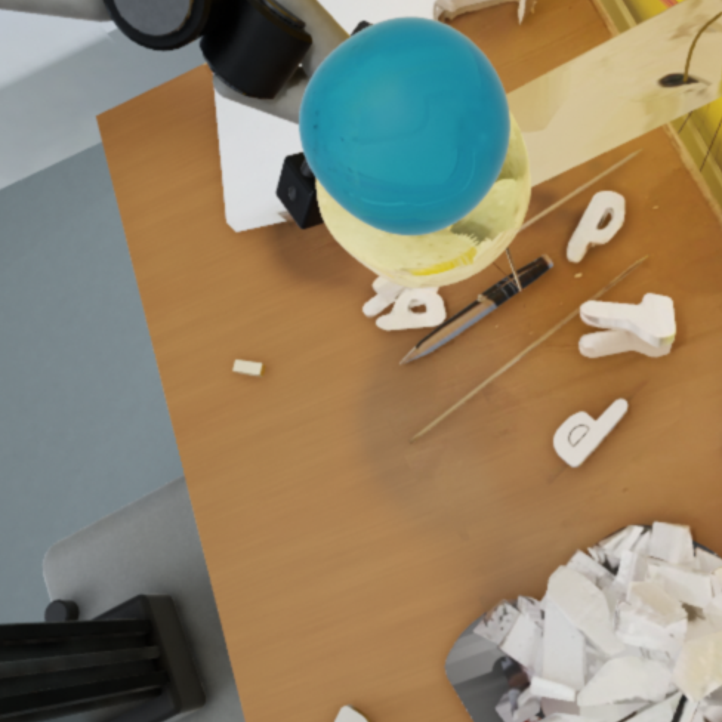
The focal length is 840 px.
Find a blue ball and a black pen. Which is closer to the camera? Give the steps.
Blue ball: at (392, 114), depth ≈ 30.0 cm
Black pen: at (503, 293), depth ≈ 67.2 cm
Comparison: 30.0 < 67.2
Closer: blue ball
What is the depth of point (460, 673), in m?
0.604
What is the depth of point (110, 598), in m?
1.209
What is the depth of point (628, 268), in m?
0.664
